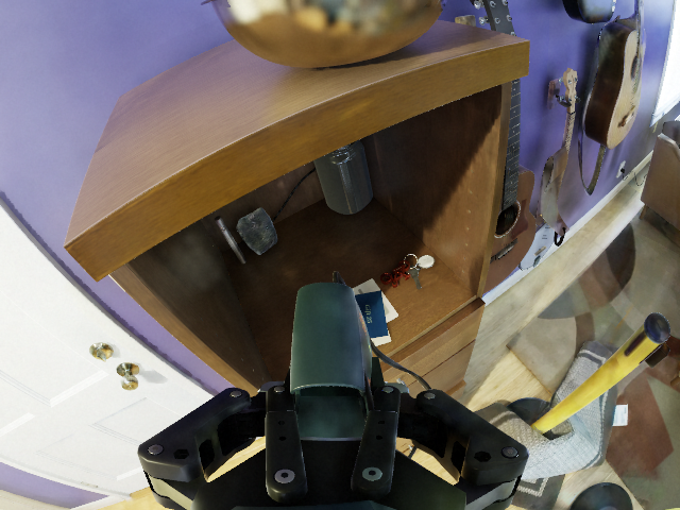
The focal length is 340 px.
If I'm looking through this camera, how far away is the guitar at (x=611, y=119)? Answer: Maybe 84.2 cm.
Is it the case that the dark grey container at (x=350, y=167) lies farther from the camera than the string instrument at (x=556, y=163)? Answer: No
I want to know how far the brown wooden furniture at (x=414, y=360) is from the camera. Answer: Roughly 49.7 cm from the viewpoint.
In the actual world, the string instrument at (x=556, y=163) is how far from the dark grey container at (x=350, y=167)? Answer: approx 80.8 cm
Which of these two is further from the camera: the spot at (x=122, y=302), the keys at (x=428, y=258)? Answer: The spot at (x=122, y=302) lies farther out.
The barrier post at (x=636, y=353) — depth? Answer: Approximately 47.9 cm.
